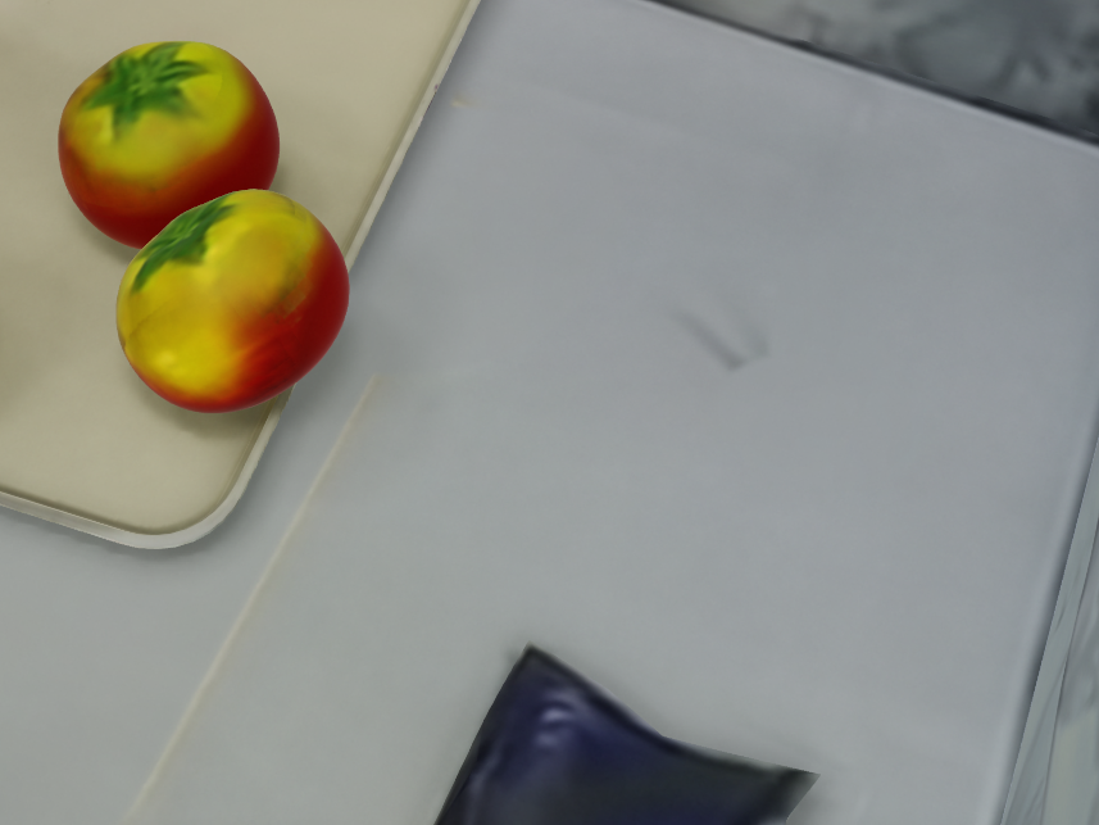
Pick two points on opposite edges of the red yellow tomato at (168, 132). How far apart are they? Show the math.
Real size ~ 7.2 cm
Endpoints: (64, 181), (262, 89)
Size in pixels = sqrt((262 - 64)**2 + (181 - 89)**2) = 218 px
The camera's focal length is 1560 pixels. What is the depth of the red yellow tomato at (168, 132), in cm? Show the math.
Depth = focal length * real size / size in pixels = 1560 * 7.2 / 218 = 51.5 cm
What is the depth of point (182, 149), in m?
0.493
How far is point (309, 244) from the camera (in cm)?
46.5
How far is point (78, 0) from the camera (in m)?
0.615
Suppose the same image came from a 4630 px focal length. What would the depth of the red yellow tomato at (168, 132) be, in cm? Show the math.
Depth = focal length * real size / size in pixels = 4630 * 7.2 / 218 = 152.9 cm
